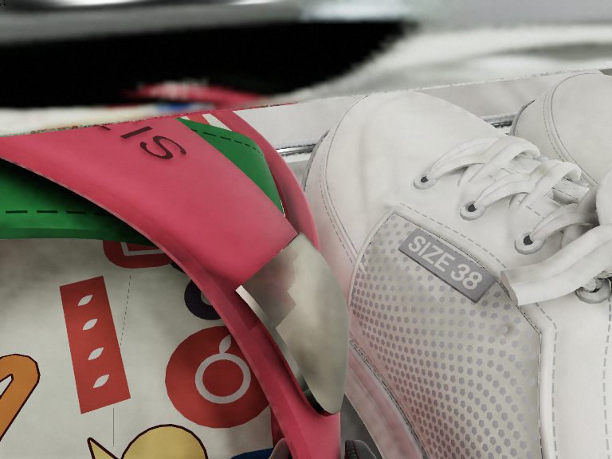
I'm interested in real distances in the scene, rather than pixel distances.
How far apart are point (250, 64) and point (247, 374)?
0.120m

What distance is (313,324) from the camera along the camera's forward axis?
0.102 m

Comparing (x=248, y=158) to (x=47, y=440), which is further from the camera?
(x=248, y=158)

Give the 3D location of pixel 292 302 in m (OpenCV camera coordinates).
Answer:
(-0.002, 0.013, 0.099)

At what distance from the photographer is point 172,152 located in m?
0.111

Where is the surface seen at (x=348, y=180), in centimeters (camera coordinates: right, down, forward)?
(1.4, -1.7, 19.1)

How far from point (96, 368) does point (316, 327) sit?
6.1 centimetres

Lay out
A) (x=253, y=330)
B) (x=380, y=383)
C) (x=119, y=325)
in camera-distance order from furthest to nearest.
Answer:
(x=380, y=383)
(x=119, y=325)
(x=253, y=330)

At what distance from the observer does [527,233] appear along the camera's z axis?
13.9 cm

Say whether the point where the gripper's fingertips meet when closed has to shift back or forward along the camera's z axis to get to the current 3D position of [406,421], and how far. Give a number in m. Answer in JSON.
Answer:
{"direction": "forward", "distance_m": 0.044}

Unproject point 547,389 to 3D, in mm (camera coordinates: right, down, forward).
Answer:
(49, 33, 115)

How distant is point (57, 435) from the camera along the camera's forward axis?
0.122m

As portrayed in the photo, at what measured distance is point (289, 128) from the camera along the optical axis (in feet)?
1.049

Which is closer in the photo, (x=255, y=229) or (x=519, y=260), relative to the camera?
(x=255, y=229)

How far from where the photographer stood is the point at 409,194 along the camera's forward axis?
17.3 centimetres

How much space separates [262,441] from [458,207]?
0.270 ft

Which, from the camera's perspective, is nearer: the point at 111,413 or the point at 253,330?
the point at 253,330

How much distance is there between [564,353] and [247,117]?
242 mm

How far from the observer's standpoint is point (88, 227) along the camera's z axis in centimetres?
11.1

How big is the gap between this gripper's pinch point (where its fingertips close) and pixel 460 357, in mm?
43

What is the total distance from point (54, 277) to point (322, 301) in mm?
78

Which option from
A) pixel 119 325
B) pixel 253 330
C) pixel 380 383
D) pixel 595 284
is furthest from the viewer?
pixel 380 383

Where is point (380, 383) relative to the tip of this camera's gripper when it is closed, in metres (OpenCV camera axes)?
(0.018, 0.005, 0.053)

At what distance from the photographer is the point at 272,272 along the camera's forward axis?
0.327 ft

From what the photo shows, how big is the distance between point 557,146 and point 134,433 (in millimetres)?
186

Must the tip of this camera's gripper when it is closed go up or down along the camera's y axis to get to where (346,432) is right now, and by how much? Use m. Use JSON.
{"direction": "down", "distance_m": 0.034}

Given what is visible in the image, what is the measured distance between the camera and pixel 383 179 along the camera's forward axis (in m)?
0.182
